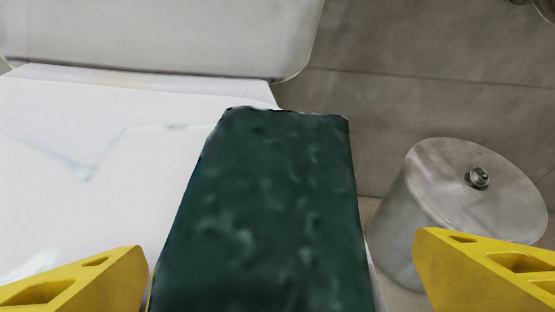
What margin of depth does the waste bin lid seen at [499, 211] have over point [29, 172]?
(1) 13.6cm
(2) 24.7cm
2
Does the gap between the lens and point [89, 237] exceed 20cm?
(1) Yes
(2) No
2
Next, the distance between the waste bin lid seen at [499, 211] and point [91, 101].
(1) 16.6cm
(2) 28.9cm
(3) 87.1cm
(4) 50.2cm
4
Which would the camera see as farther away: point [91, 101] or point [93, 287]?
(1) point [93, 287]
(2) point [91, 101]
2
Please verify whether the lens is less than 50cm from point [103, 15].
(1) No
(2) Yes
2
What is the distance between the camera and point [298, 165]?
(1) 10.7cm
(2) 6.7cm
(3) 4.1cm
1
